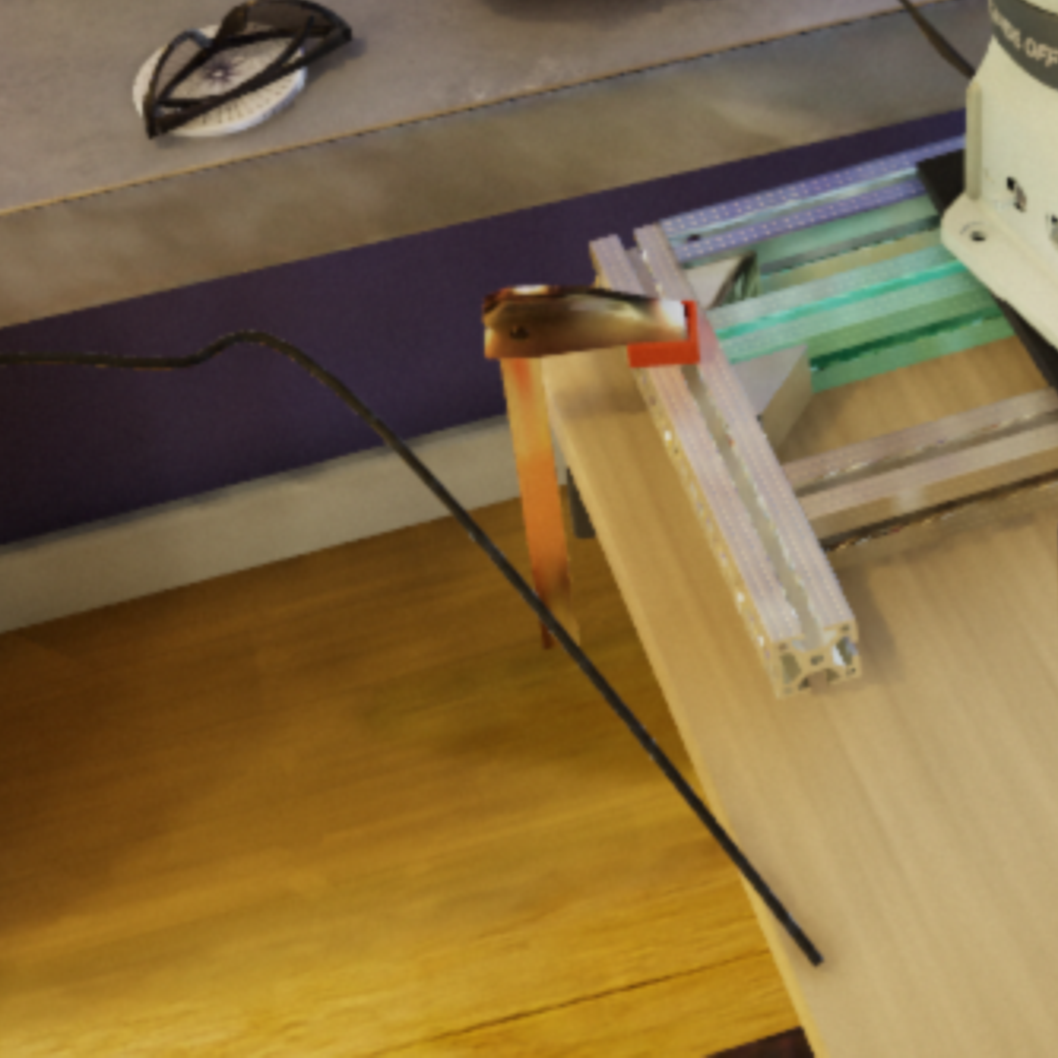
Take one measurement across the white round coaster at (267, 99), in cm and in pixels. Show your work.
True span ≈ 7.1 cm
Edges: (189, 136), (300, 87)
Span in the image = sqrt((300 - 189)^2 + (136 - 87)^2) = 121 px
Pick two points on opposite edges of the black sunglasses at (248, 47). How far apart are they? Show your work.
True span ≈ 12.5 cm
Edges: (143, 98), (329, 9)
Span in the image = sqrt((329 - 143)^2 + (98 - 9)^2) = 206 px
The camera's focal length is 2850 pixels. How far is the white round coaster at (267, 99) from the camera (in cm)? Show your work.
Distance = focal length * true span / span in the image = 2850 * 7.1 / 121 = 167.2 cm
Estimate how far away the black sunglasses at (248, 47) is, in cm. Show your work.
Distance = focal length * true span / span in the image = 2850 * 12.5 / 206 = 172.9 cm
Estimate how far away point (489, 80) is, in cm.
166.2
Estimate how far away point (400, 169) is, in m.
1.671
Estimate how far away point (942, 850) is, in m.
1.171
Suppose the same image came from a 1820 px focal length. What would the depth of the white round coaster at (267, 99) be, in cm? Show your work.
Distance = focal length * true span / span in the image = 1820 * 7.1 / 121 = 106.8 cm
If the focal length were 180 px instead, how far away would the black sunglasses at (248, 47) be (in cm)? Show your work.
Distance = focal length * true span / span in the image = 180 * 12.5 / 206 = 10.9 cm
